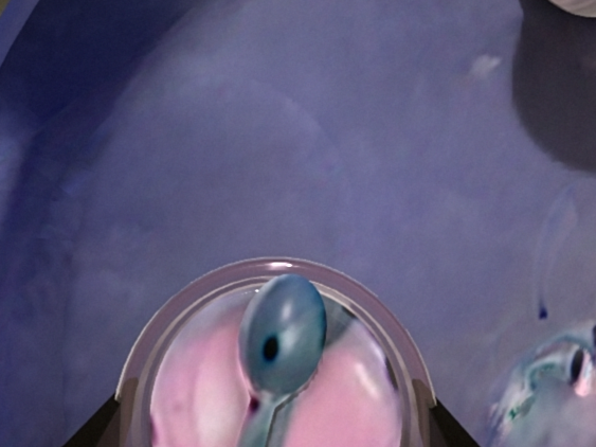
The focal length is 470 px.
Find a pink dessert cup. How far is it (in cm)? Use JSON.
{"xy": [286, 375], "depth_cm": 11.2}
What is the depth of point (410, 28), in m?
0.176
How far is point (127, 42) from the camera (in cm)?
16.2
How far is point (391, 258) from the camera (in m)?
0.169
